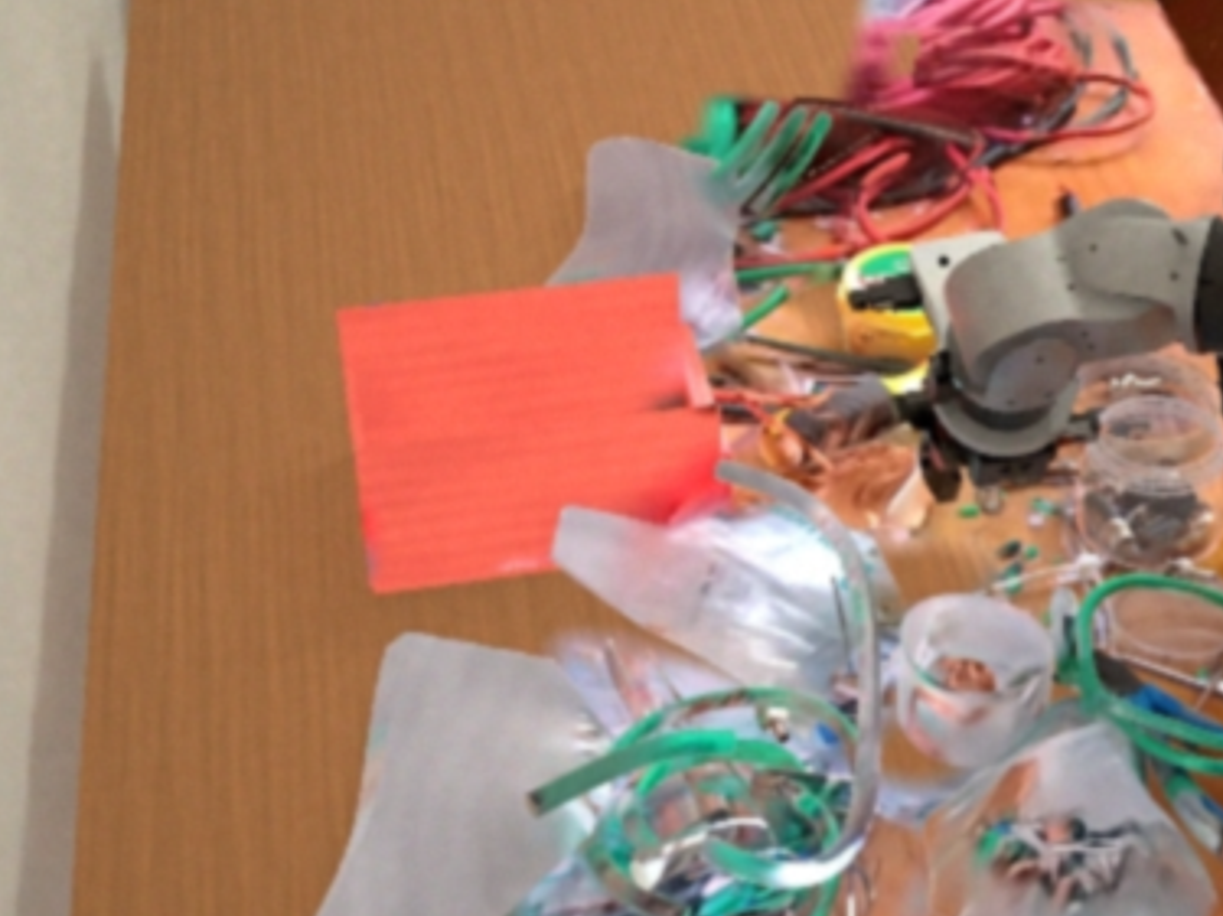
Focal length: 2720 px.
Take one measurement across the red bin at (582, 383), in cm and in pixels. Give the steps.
True size ≈ 16.6 cm
Edges: (355, 451), (720, 406)
Size in the image = √((720 − 355)² + (451 − 406)²) = 368 px
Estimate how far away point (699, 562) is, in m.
1.269
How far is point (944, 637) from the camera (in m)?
1.232
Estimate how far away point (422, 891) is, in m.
1.093
